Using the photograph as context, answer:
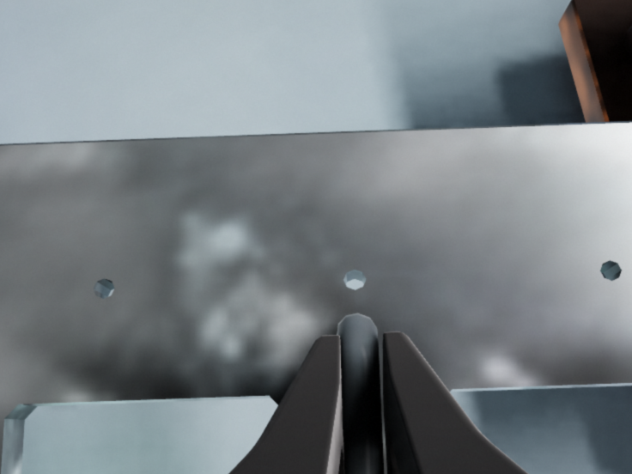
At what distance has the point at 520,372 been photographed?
0.126 m

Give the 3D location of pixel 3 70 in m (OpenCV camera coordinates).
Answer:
(-0.147, -0.078, 0.389)

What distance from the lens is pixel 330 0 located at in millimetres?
394

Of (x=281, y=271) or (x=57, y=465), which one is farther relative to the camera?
(x=57, y=465)

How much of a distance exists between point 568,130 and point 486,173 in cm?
1.6

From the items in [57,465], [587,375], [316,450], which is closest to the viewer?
[316,450]

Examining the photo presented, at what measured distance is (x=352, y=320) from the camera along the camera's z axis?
4.55 inches

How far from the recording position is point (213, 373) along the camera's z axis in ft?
0.422

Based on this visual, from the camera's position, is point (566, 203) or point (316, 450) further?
point (566, 203)

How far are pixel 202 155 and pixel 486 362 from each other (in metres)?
0.058

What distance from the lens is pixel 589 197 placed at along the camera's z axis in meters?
0.133

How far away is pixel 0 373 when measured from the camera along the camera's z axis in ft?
0.427

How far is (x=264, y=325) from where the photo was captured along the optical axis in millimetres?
130

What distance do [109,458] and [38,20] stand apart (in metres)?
0.208

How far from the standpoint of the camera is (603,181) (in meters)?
0.133

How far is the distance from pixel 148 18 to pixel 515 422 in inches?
9.92

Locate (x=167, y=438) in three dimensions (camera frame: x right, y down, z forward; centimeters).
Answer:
(-6.3, 8.5, 34.8)

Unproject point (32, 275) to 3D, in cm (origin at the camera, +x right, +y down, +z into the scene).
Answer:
(-4.6, 0.6, 13.4)

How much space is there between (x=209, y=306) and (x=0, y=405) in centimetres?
3.6

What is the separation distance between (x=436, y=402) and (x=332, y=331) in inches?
1.65

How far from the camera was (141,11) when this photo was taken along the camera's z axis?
0.395 metres

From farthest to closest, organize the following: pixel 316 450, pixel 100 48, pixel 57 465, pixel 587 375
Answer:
pixel 100 48 > pixel 57 465 > pixel 587 375 > pixel 316 450
